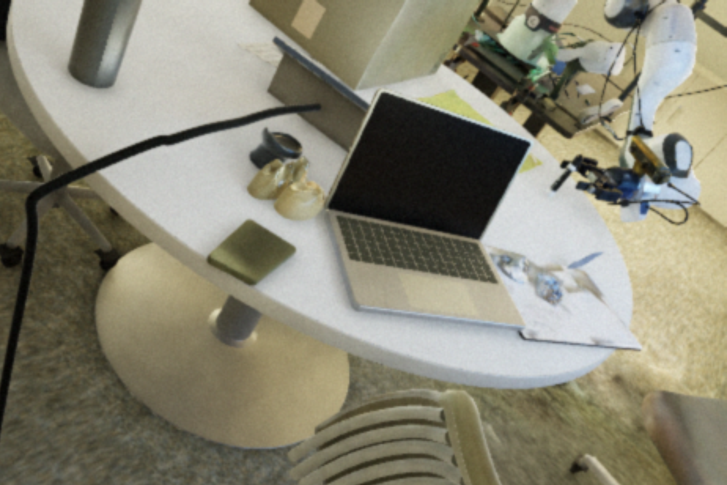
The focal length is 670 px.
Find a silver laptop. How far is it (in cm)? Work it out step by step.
Position in the image: (391, 191)
Edges: (418, 319), (443, 108)
Span in the image = √((443 - 418)² + (319 - 108)²) = 212 px
True span ≈ 33.5 cm
Distance = focal length × true span / span in the image = 670 × 33.5 / 212 = 105.9 cm
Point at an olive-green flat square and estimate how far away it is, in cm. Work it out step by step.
Position in the image: (254, 262)
Edges: (231, 234), (270, 273)
Span in the image = √((270 - 231)² + (273 - 234)²) = 55 px
True span ≈ 7.7 cm
Distance = focal length × true span / span in the image = 670 × 7.7 / 55 = 93.8 cm
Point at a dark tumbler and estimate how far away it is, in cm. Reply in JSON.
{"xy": [114, 21], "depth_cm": 95.8}
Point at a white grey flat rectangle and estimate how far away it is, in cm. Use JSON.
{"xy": [551, 306], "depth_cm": 116.9}
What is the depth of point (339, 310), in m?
0.899
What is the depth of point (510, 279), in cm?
117.2
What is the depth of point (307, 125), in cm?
126.8
